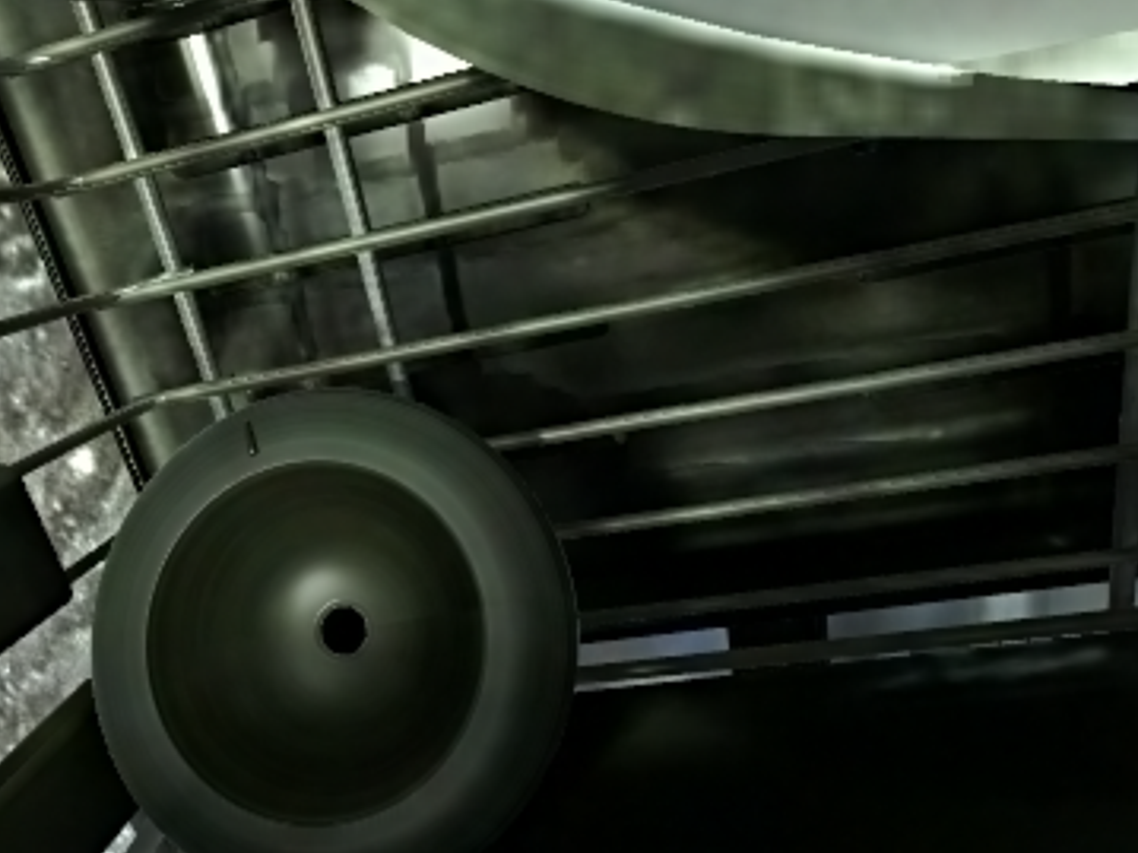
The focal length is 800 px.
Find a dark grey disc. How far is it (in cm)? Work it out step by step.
Location: (286, 730)
Endpoints: (91, 646), (579, 646)
Size in the image = 579 − 91 = 488 px
True size ≈ 8.6 cm
Distance = focal length × true size ÷ size in the image = 800 × 8.6 ÷ 488 = 14.1 cm
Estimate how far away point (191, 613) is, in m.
0.148
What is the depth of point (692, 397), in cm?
21.2
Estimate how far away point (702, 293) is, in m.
0.151
